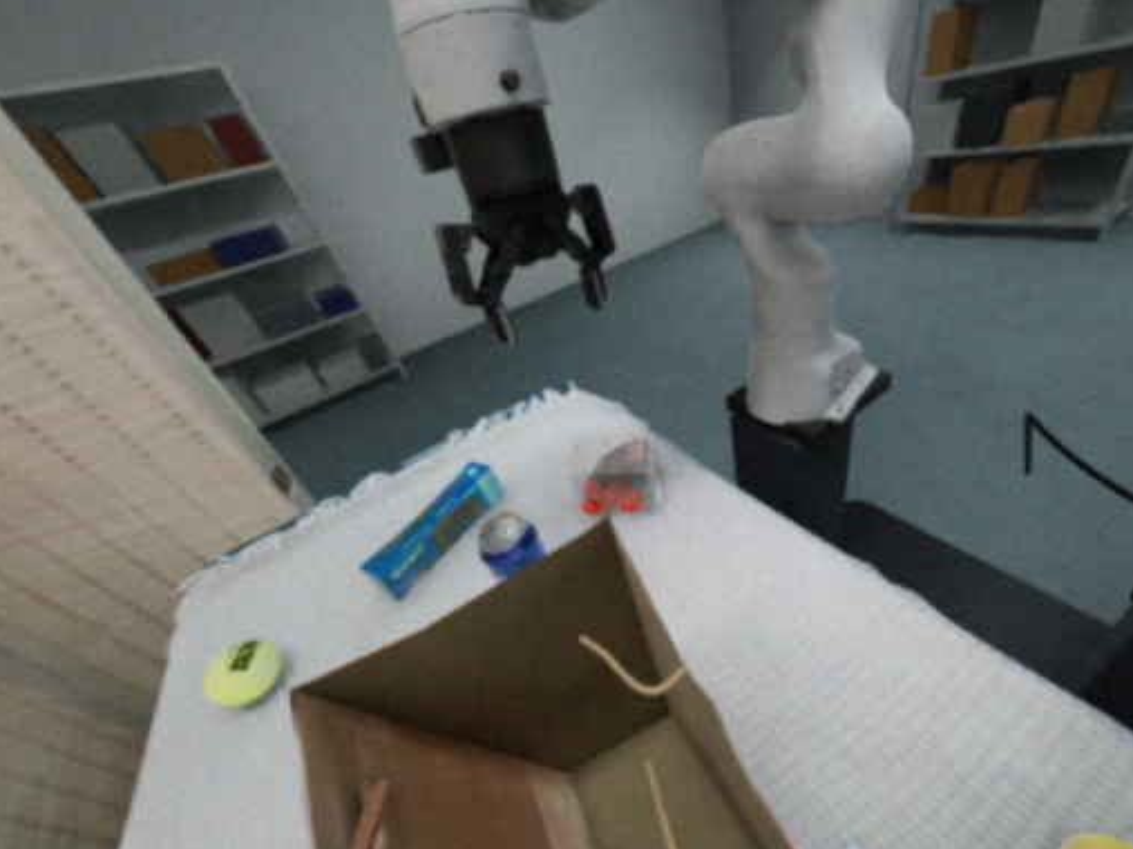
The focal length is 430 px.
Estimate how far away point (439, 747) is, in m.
0.246
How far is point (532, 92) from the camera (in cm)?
28.7
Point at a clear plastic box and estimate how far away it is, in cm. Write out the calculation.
Pixel: (602, 483)
Edges: (568, 473), (663, 473)
Size in the image = 663 - 568 = 95 px
True size: about 13.5 cm
Depth = focal length * true size / size in the image = 430 * 13.5 / 95 = 61.1 cm
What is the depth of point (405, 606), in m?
0.561
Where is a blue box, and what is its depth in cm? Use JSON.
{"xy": [403, 564], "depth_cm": 56.5}
